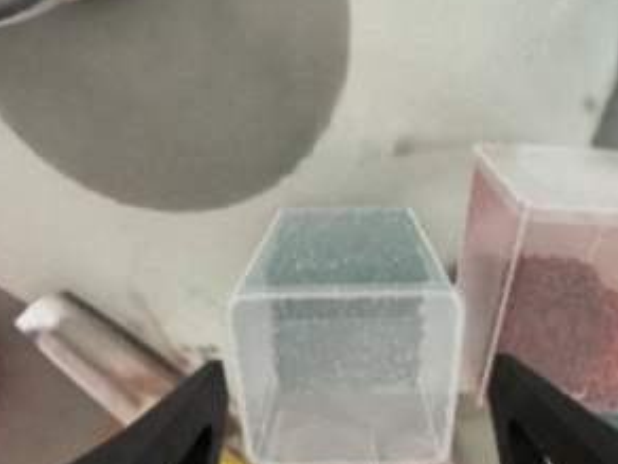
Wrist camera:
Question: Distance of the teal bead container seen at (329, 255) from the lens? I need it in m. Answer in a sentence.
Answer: In camera coordinates, the teal bead container seen at (329, 255) has a depth of 0.120m.

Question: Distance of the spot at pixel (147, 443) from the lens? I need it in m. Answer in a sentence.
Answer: In camera coordinates, the spot at pixel (147, 443) has a depth of 0.076m.

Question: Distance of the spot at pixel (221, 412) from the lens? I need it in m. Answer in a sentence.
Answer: In camera coordinates, the spot at pixel (221, 412) has a depth of 0.112m.

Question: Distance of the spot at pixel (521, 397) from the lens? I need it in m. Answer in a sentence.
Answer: In camera coordinates, the spot at pixel (521, 397) has a depth of 0.088m.

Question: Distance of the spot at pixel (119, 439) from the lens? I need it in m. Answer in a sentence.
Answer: In camera coordinates, the spot at pixel (119, 439) has a depth of 0.078m.

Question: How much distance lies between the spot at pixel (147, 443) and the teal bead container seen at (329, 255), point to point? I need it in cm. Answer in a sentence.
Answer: A straight line from the spot at pixel (147, 443) to the teal bead container seen at (329, 255) would be 6.1cm long.

